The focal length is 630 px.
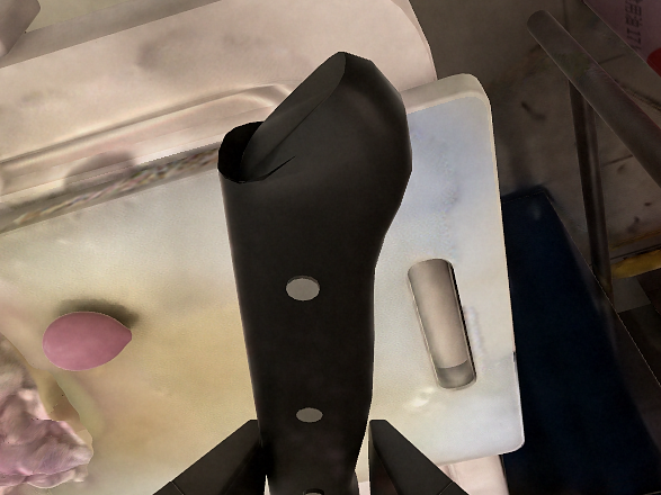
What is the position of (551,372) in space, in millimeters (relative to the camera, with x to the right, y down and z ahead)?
(275, 156, 779)

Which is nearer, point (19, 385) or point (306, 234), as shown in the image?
point (306, 234)

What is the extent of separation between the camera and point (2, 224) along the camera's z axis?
21.7 cm

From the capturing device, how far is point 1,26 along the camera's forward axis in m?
0.19

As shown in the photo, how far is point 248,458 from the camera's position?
0.12 meters

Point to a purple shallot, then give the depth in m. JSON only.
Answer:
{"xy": [104, 342], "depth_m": 0.229}

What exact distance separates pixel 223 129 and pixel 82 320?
0.09 m

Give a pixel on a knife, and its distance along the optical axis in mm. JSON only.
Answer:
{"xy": [341, 120], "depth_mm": 74}

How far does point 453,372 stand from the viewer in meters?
0.30

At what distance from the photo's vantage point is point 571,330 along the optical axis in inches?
32.12

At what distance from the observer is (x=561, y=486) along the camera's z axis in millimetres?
675

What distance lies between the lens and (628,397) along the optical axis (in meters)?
0.72

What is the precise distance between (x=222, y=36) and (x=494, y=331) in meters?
0.16

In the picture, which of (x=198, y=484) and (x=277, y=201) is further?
(x=198, y=484)

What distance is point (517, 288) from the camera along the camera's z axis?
0.90m

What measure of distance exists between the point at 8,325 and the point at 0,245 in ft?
0.14

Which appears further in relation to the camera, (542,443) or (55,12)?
(542,443)

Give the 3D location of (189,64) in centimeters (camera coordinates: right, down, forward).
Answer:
(-4.3, -5.6, 19.2)

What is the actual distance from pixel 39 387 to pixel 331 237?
22.4 centimetres
